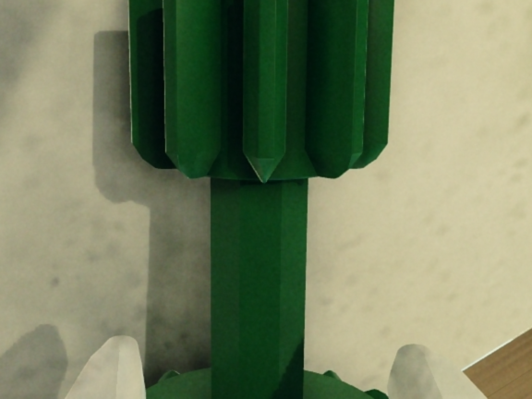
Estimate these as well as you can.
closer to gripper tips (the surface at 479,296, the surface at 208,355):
The surface at 208,355.
